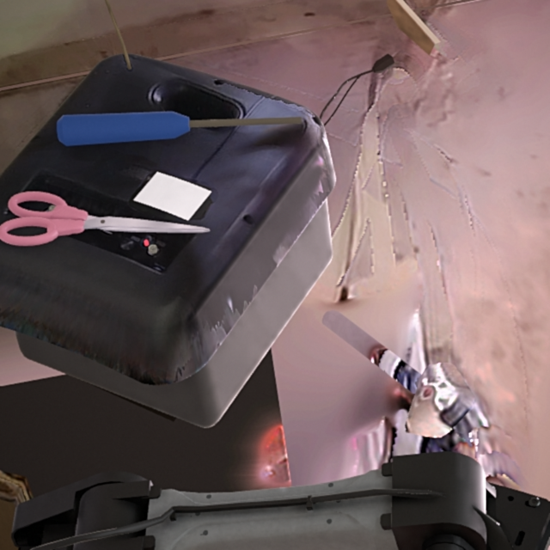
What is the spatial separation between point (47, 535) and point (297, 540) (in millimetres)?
224

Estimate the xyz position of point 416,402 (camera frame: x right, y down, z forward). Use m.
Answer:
(0.161, 0.146, 2.231)

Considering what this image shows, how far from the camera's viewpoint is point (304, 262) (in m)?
1.864

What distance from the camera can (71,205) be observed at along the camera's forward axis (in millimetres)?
1767

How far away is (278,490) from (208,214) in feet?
1.022

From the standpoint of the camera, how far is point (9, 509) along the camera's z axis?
1981 mm

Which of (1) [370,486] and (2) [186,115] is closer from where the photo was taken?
(1) [370,486]

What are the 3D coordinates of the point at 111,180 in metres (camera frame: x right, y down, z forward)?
(-0.147, -0.085, 1.761)

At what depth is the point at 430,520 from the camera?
57.10 inches

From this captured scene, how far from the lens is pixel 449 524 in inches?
57.00

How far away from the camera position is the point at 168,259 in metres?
1.714

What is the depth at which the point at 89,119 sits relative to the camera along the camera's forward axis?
70.07 inches

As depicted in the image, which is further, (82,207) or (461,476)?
(82,207)

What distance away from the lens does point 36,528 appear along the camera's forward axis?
5.249 feet

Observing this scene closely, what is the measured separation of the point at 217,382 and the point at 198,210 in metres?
0.162

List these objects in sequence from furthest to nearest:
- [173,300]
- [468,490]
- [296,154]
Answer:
[296,154] → [173,300] → [468,490]
